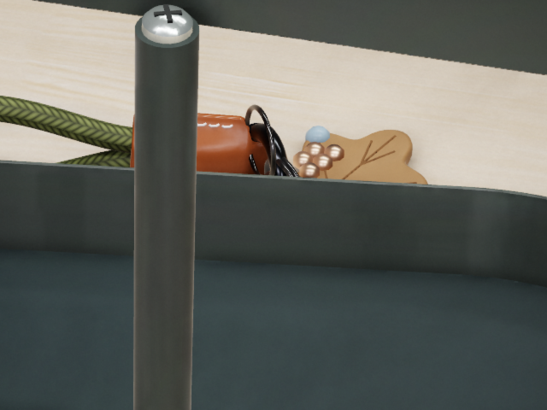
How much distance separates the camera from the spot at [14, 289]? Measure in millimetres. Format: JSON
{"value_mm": 706}

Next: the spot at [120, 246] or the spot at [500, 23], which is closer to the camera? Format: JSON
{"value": "spot at [500, 23]"}

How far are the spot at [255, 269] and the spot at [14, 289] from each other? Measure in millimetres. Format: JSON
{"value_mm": 65}

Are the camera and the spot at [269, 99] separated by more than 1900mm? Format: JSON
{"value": false}

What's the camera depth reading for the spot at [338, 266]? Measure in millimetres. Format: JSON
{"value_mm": 715}

